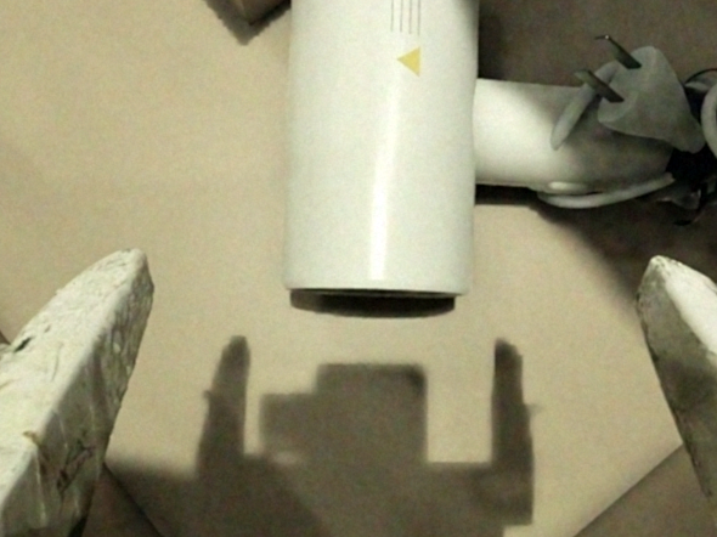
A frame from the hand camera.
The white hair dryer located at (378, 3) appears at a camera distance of 212 millimeters.
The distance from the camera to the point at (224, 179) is 279 millimeters.
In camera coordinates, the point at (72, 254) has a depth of 275 millimeters.
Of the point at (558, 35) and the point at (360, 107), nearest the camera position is the point at (360, 107).
